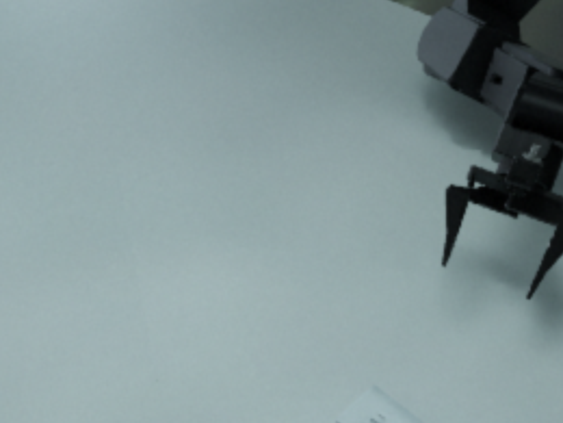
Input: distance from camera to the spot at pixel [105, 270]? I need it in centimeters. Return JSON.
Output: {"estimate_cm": 113.3}
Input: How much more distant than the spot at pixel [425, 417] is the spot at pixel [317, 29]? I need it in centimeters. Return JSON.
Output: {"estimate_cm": 53.3}
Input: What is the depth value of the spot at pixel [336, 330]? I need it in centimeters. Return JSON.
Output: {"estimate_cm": 101.1}
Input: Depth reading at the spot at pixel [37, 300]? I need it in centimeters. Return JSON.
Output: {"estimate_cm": 111.2}
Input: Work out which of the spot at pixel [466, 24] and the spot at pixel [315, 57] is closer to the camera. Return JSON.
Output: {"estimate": "spot at pixel [466, 24]"}
